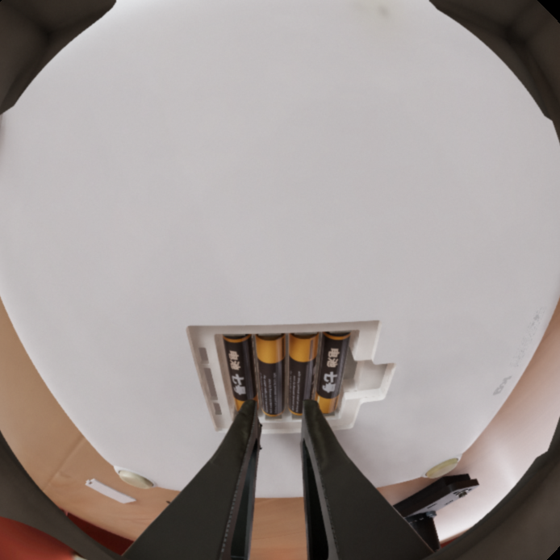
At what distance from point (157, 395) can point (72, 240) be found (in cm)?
6.6

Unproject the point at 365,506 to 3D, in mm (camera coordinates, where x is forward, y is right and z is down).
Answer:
(41, 19, 48)

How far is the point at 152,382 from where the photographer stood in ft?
0.291

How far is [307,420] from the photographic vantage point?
7.9 centimetres

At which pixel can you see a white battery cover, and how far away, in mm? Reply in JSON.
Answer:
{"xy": [109, 492], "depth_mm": 217}

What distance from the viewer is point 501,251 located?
69mm

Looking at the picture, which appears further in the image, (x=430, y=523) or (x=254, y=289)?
(x=430, y=523)

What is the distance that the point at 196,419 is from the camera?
0.098 m

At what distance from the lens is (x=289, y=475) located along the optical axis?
0.125 meters

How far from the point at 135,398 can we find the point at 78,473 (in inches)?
11.25

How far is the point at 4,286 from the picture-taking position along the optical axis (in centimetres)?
7.0

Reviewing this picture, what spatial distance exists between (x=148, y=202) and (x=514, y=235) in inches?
4.46

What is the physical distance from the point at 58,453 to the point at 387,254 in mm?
358

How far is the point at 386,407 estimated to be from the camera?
98mm

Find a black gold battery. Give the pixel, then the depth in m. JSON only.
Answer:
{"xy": [332, 379], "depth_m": 0.094}

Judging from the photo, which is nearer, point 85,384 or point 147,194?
point 147,194

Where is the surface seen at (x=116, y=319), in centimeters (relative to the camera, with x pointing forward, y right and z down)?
(7.6, -5.3, 1.3)

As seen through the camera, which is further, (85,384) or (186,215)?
(85,384)

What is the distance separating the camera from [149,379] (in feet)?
0.289
